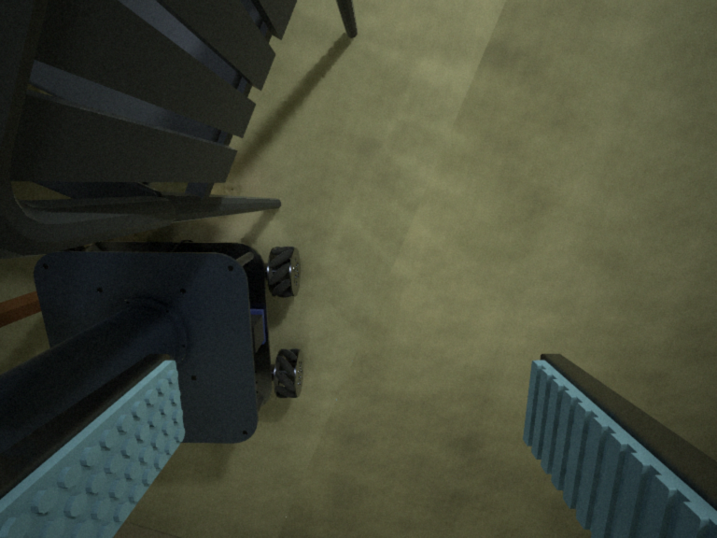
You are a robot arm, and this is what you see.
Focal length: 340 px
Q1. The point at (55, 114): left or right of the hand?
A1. left

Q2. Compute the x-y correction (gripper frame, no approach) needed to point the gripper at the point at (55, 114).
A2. 20.0 centimetres to the left, then 10.3 centimetres up

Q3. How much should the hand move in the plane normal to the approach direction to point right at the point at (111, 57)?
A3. 17.7 centimetres to the left, then 14.7 centimetres up

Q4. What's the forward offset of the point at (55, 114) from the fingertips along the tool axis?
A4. 15.1 centimetres

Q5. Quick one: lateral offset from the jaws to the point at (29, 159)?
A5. 21.5 centimetres to the left

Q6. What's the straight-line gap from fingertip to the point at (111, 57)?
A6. 29.3 centimetres

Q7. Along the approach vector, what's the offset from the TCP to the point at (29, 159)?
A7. 14.2 centimetres

